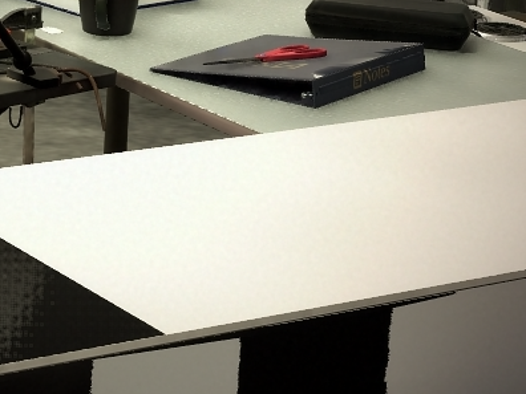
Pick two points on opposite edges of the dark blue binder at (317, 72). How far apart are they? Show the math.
Physical size ≈ 32.3 cm
Endpoints: (162, 63), (402, 77)
Apparent size = sqrt((402 - 162)^2 + (77 - 63)^2) = 240 px
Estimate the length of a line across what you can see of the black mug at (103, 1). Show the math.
Physical size ≈ 8.3 cm
Endpoints: (78, 1), (137, 1)
Apparent size = 137 - 78 = 59 px
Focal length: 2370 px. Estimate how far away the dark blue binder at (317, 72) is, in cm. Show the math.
Distance = focal length * physical size / apparent size = 2370 * 32.3 / 240 = 319.0 cm
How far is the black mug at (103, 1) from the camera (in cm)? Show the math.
Distance = focal length * physical size / apparent size = 2370 * 8.3 / 59 = 333.4 cm
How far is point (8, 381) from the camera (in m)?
1.483
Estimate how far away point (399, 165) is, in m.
2.330
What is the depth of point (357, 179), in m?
2.275
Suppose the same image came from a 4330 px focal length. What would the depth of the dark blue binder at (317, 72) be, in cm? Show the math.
Distance = focal length * physical size / apparent size = 4330 * 32.3 / 240 = 582.7 cm
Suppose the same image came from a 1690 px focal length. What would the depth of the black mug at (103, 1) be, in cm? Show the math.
Distance = focal length * physical size / apparent size = 1690 * 8.3 / 59 = 237.7 cm
